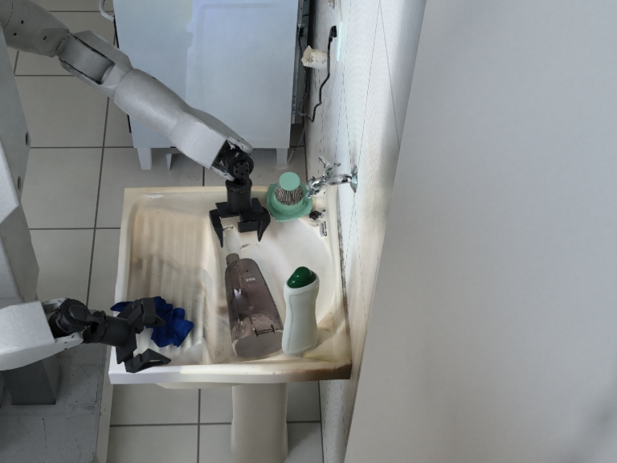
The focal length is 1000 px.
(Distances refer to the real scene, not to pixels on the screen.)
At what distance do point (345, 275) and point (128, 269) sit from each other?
1.635ft

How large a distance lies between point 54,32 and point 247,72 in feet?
3.524

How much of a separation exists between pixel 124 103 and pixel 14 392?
3.045 ft

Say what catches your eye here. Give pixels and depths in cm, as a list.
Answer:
- chrome tap [315, 186]: 203.4 cm
- translucent dust cup [257, 326]: 231.6 cm
- mint green vacuum filter [287, 206]: 237.7 cm
- white bottle [294, 342]: 213.9 cm
- black power cord [333, 33]: 234.1 cm

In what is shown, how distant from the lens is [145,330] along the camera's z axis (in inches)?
87.87

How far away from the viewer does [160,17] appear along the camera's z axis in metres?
3.020

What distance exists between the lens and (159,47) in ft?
10.226

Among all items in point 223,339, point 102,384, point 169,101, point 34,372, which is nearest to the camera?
point 169,101

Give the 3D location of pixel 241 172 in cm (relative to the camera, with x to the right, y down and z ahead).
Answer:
(-15.1, -13.3, 226.0)

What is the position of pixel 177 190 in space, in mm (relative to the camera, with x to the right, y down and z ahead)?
(-317, -98, 2428)

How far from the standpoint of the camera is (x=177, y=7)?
299.4 cm

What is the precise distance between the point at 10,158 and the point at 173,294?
0.536 m

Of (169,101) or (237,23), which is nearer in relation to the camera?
(169,101)

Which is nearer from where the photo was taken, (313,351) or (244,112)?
(313,351)

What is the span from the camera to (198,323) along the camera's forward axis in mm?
2283

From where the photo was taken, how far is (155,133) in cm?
343.7

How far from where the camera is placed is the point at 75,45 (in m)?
2.267

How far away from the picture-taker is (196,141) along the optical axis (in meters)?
2.256
